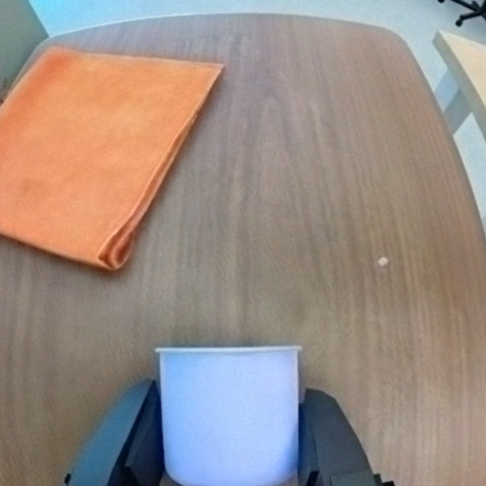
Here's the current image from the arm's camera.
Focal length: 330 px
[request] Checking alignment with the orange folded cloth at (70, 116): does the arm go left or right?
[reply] Left
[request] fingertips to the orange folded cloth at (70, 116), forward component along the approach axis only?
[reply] 10.9 cm
